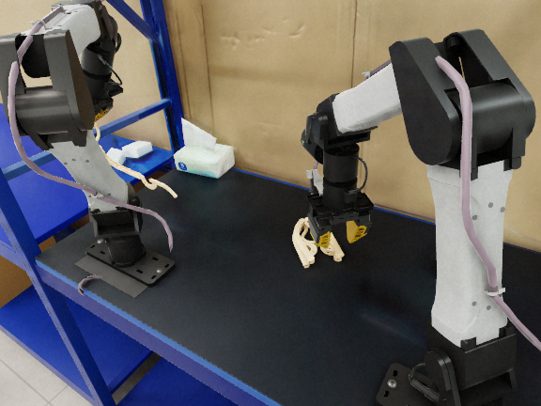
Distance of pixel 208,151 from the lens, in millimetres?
Around 1067mm.

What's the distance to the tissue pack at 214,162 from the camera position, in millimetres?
Around 1037mm.

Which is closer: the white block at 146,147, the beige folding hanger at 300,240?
The beige folding hanger.

